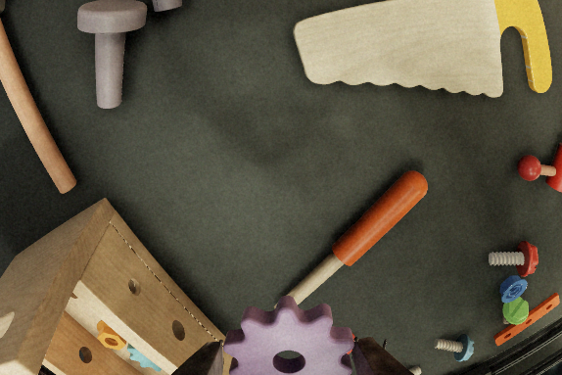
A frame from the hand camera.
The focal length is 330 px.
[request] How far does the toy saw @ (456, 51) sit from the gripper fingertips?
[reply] The gap is 17.8cm.
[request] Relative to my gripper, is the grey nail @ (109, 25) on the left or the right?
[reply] Left.
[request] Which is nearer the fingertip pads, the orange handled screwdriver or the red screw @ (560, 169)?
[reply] The orange handled screwdriver — that one's closer.
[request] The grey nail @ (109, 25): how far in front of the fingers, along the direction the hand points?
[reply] 6.3cm or so.
